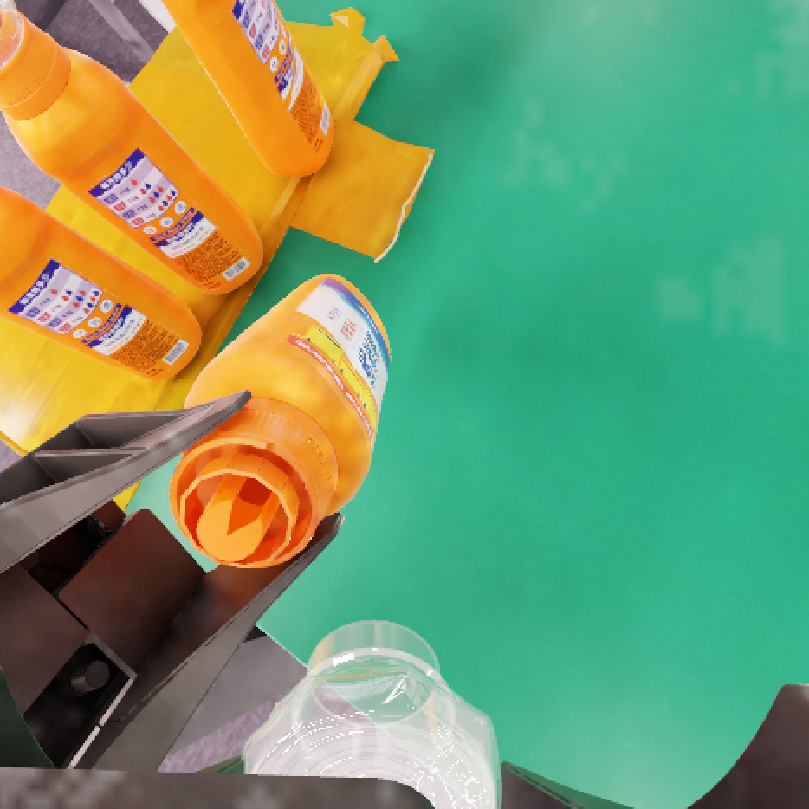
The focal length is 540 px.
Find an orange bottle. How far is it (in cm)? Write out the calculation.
Location: (338, 383)
Opposite edges: (213, 358), (354, 494)
Apparent span = √((354 − 213)² + (494 − 358)²) = 196 px
Real span ≈ 7.8 cm
Depth = focal length × real span ÷ apparent span = 540 × 7.8 ÷ 196 = 21.5 cm
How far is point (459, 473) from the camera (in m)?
0.45
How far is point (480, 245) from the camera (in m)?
0.50
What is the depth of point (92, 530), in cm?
21.3
